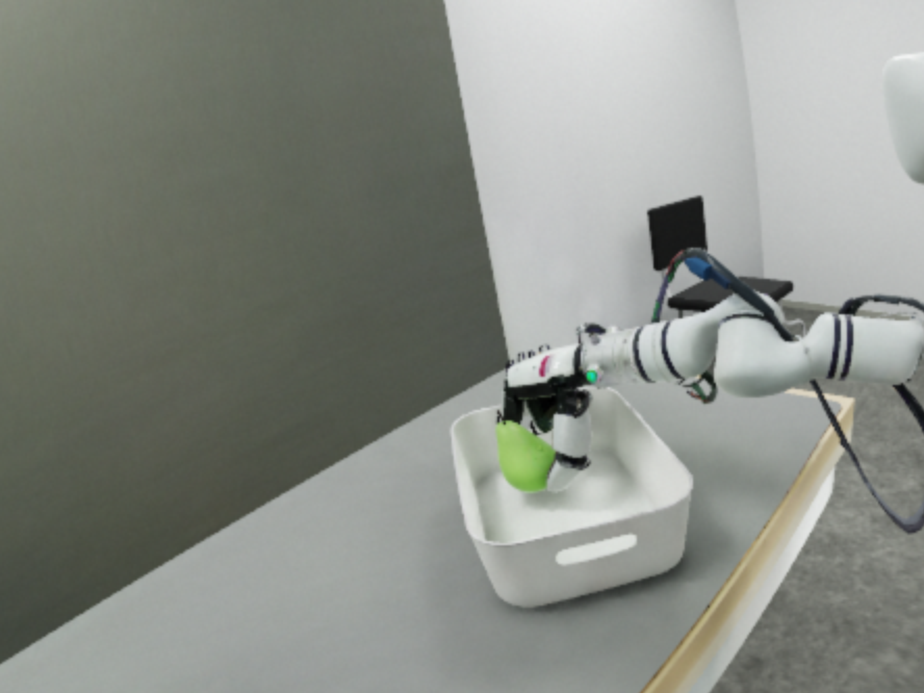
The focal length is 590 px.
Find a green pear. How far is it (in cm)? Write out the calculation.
Location: (533, 463)
Edges: (503, 476), (531, 433)
Span in pixels = √((531 - 503)² + (476 - 433)²) = 51 px
Real span ≈ 5.9 cm
Depth = focal length × real span / span in pixels = 590 × 5.9 / 51 = 68.3 cm
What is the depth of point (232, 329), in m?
1.326
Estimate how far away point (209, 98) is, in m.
1.141
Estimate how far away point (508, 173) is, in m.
1.981
